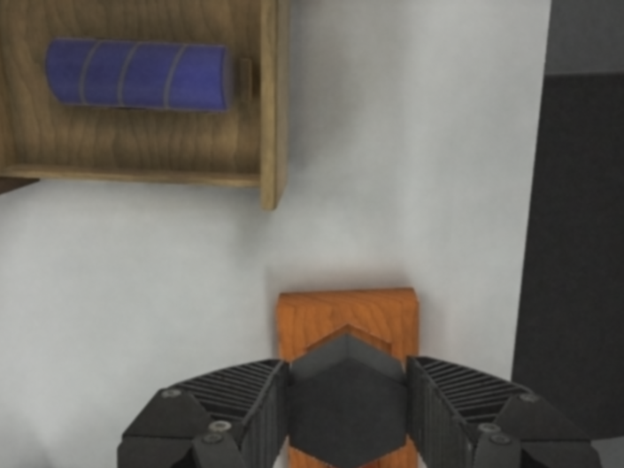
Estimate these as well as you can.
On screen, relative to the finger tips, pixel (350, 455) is lower.
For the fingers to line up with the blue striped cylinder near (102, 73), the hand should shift 0.088m to the left.
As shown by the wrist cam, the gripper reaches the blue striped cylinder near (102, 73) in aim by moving up.
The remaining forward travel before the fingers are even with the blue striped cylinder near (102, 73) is 0.011m.
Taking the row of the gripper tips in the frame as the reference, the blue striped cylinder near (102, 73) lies above it.
